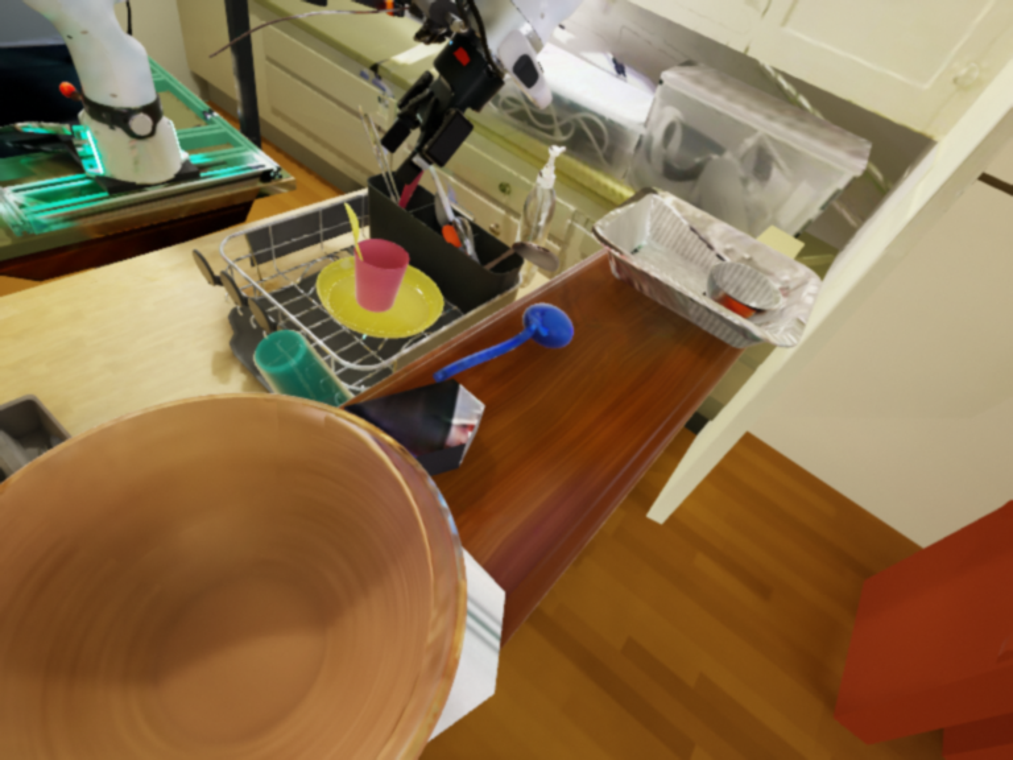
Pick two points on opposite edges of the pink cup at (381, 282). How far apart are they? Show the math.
Physical size: about 10.4 cm
Edge pixels: (381, 240), (381, 312)
Size in the image = 312 - 240 = 72 px
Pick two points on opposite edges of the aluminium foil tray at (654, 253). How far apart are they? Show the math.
Physical size: about 33.4 cm
Edge pixels: (603, 217), (805, 325)
Size in the image = sqrt((805 - 603)^2 + (325 - 217)^2) = 229 px
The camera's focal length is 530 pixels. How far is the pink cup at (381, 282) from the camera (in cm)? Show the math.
Depth = focal length * physical size / size in the image = 530 * 10.4 / 72 = 76.6 cm
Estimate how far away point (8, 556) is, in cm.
31.1
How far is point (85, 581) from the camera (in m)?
0.351
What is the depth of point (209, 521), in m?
0.408
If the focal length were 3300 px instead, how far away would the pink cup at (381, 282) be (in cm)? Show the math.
Depth = focal length * physical size / size in the image = 3300 * 10.4 / 72 = 476.7 cm
